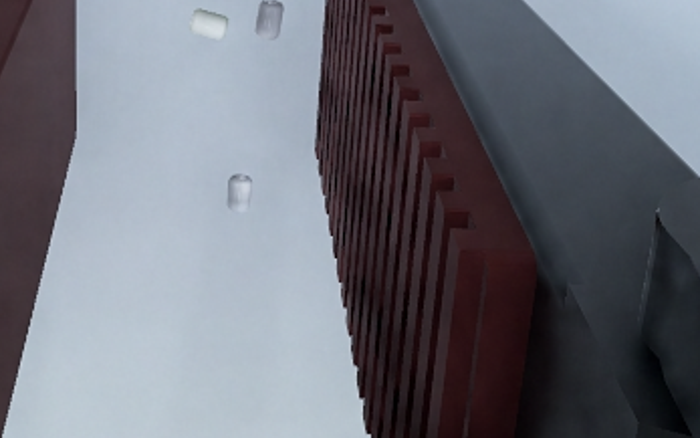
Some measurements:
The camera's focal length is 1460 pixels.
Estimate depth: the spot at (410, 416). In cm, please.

7.1 cm

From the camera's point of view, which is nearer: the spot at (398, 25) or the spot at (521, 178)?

The spot at (521, 178)

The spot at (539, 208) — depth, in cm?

6.1 cm

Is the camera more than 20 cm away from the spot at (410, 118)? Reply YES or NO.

NO

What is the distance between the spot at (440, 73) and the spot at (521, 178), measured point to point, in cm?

1.7 cm

